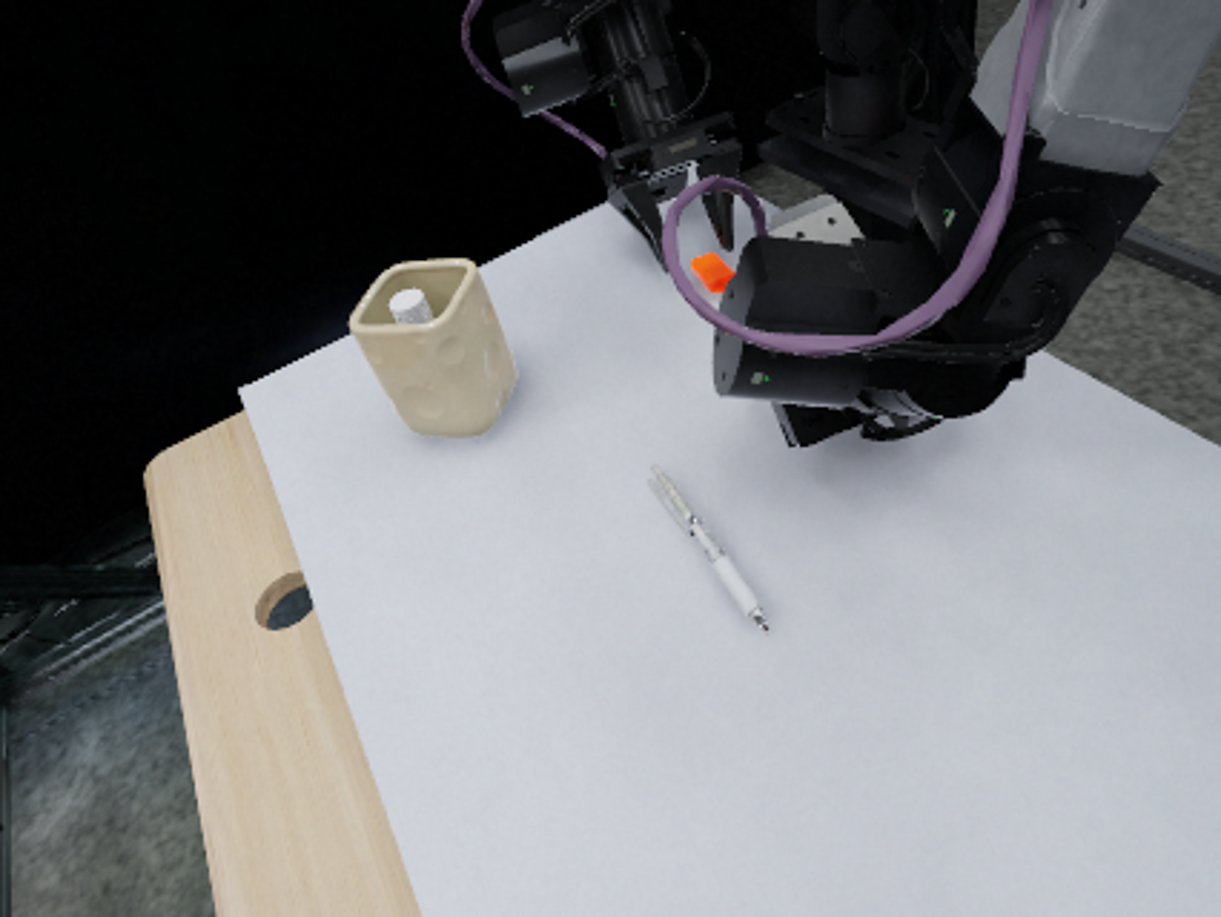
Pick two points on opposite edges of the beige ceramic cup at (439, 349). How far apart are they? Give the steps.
True span ≈ 14.2 cm
Edges: (396, 263), (482, 435)
Span in pixels = √((482 - 396)² + (435 - 263)²) = 192 px
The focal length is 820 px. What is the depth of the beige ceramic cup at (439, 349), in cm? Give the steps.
Depth = focal length · true span / span in pixels = 820 · 14.2 / 192 = 60.6 cm
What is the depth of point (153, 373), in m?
1.514
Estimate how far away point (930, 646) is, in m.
0.424
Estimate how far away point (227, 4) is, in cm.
125.6
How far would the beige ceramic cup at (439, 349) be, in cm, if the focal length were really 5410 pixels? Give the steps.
Depth = focal length · true span / span in pixels = 5410 · 14.2 / 192 = 400.1 cm
